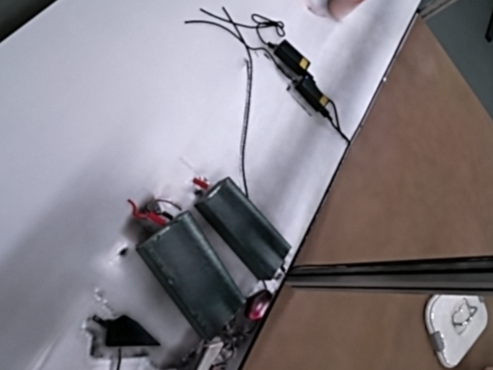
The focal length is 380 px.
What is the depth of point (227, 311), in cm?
77.2
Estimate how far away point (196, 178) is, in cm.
80.9
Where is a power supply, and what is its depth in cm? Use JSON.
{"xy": [223, 196], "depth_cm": 80.7}
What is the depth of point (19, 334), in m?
0.623
